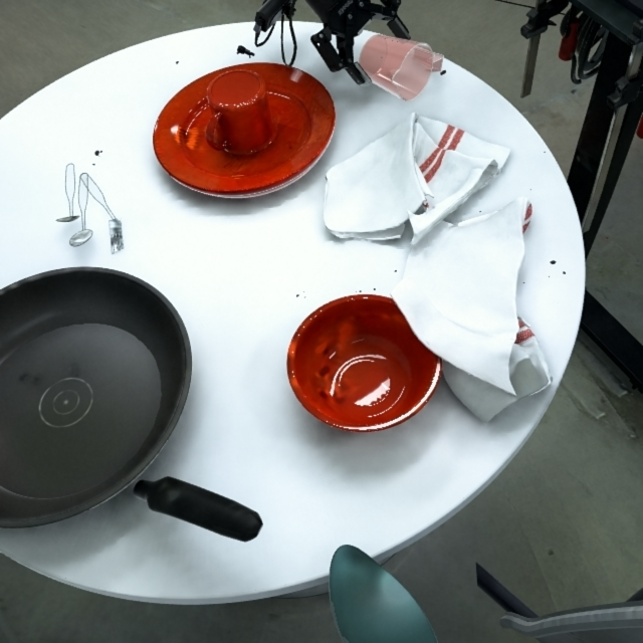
[INFO] real distance the white red striped towel located at <448, 271> to the red bowl located at <371, 348>: 14 cm
[INFO] viewer distance to the spot at <322, 174>: 101 cm
[INFO] straight-line distance the red mug located at <246, 111> to the fork located at <99, 197>: 24 cm
[INFO] the white red striped towel located at <448, 271> z-depth: 89 cm
[INFO] lens-to-red bowl located at <371, 348> distance: 85 cm
